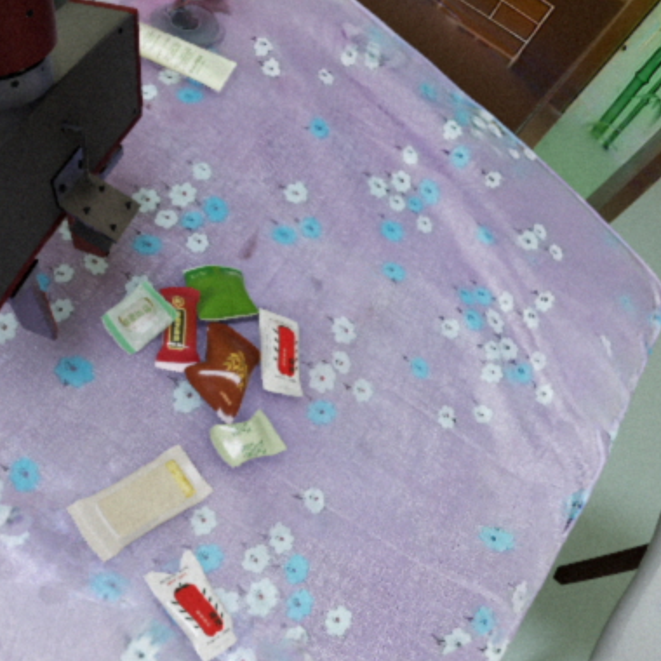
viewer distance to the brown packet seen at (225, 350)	0.473 m
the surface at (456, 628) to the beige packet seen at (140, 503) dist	0.263 m
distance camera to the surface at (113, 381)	0.452 m
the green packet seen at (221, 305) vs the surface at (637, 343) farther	The surface at (637, 343)
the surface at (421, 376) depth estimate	0.557 m
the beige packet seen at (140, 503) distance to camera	0.404 m
